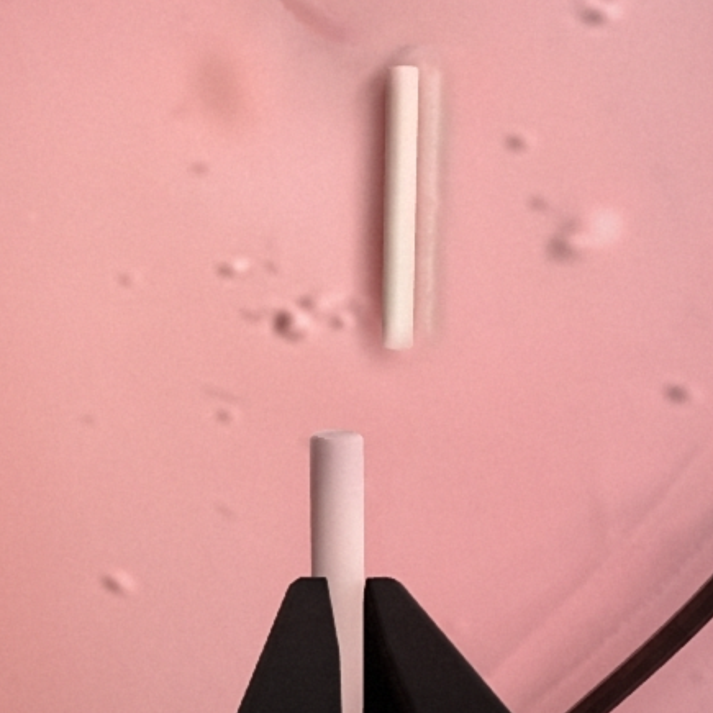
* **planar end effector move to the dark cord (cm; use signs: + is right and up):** (5.4, -5.1)
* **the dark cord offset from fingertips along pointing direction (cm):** 4.9
